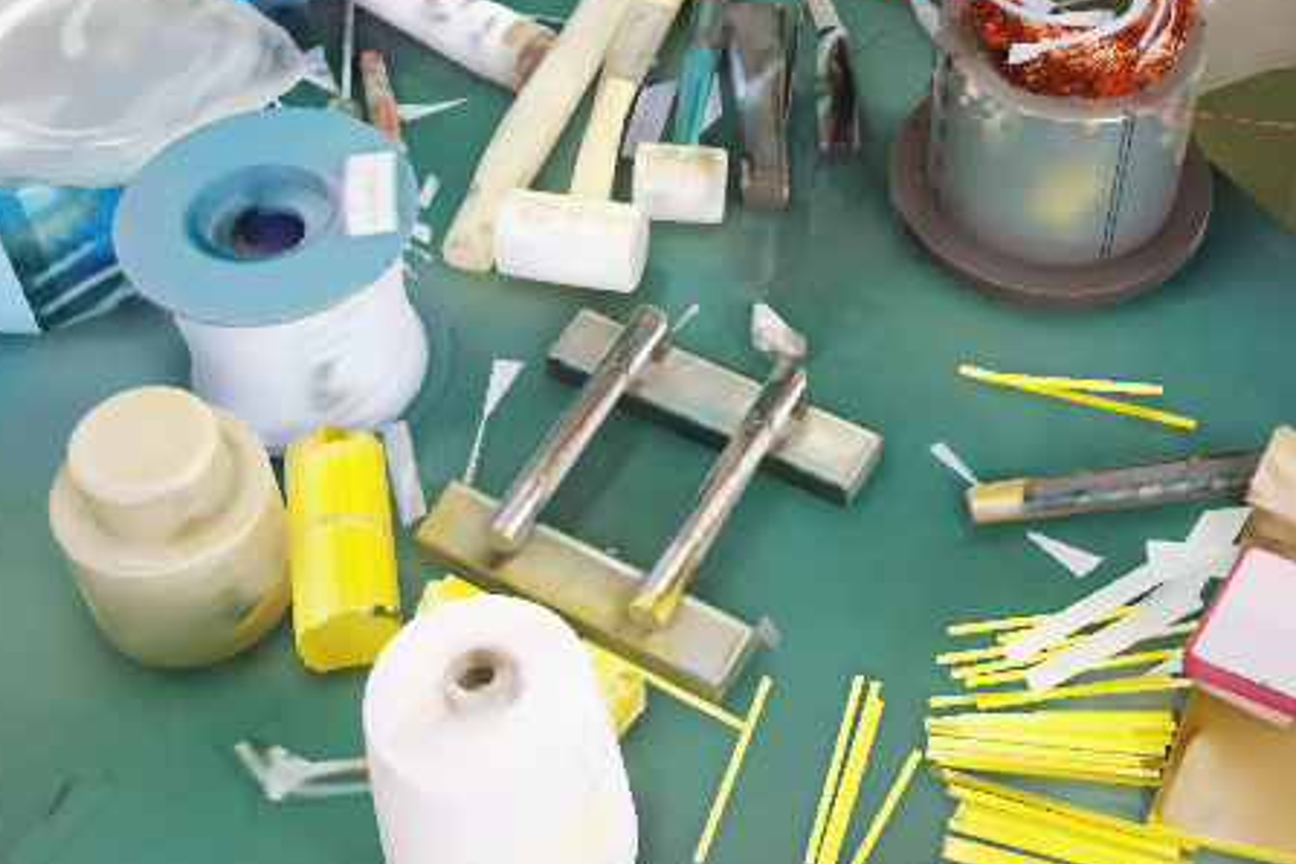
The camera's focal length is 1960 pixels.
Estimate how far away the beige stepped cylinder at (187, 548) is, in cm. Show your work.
Actual size ~ 15.2 cm
Edge pixels: (112, 397), (239, 652)
Size in the image = sqrt((239 - 112)**2 + (652 - 397)**2) = 285 px
Distance = focal length * actual size / size in the image = 1960 * 15.2 / 285 = 104.5 cm
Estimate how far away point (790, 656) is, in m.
1.04
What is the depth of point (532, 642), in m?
0.86
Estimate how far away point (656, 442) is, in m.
1.13
